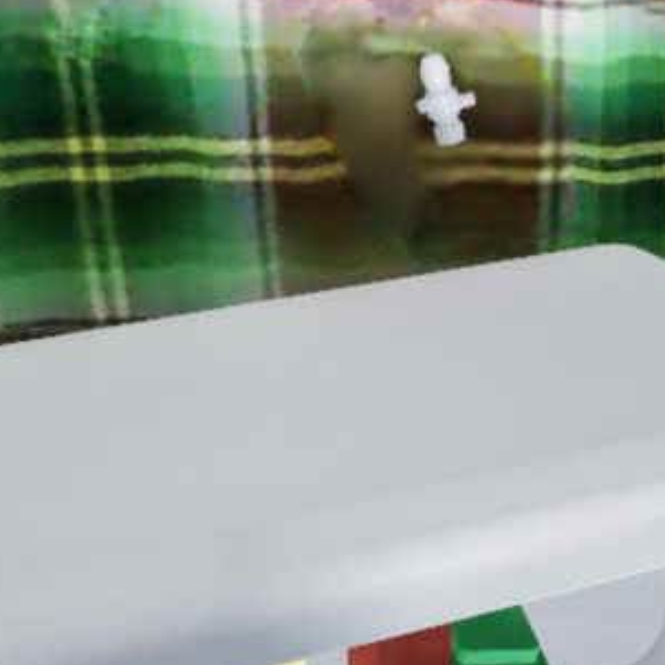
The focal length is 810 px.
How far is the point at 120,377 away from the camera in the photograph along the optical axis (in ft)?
0.56

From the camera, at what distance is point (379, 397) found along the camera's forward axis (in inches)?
5.64

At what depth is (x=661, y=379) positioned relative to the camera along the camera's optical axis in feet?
0.43

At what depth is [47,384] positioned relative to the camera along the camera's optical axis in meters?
0.17

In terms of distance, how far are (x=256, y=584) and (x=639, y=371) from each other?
0.263 feet

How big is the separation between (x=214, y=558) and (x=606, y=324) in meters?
0.10

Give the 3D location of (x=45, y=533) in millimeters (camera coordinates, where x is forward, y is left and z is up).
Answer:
(120, 37, -26)

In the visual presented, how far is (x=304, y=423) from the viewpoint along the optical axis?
0.14 m

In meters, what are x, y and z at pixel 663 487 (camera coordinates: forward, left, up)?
(0.088, -0.037, -0.017)

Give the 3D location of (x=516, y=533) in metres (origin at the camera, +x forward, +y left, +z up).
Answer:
(0.086, -0.020, -0.021)

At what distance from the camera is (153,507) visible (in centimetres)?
12.2

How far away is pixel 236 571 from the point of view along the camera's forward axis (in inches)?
3.43

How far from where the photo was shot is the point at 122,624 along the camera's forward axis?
85 mm

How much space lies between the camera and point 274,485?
121mm
